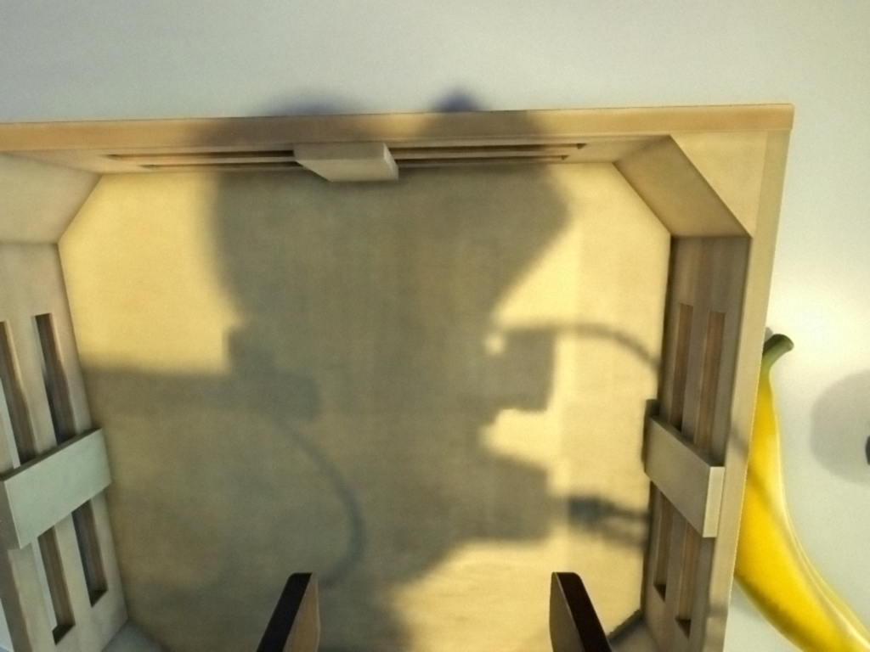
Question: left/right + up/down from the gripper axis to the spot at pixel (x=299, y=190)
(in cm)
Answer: Shift 6.0 centimeters left and 12.1 centimeters up.

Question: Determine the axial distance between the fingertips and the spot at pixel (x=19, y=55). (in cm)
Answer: 9.7 centimeters from the fingertips.

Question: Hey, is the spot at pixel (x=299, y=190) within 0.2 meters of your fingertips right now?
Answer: yes

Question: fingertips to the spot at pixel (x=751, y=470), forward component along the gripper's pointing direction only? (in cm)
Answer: Around 6.2 centimeters to go.

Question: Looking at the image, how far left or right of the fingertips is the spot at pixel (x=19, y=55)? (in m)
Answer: 0.181 meters left, roughly.

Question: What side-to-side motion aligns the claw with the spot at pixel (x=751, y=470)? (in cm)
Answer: Best guess: 13.6 centimeters right.

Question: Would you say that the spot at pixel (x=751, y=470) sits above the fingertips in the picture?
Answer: Yes.

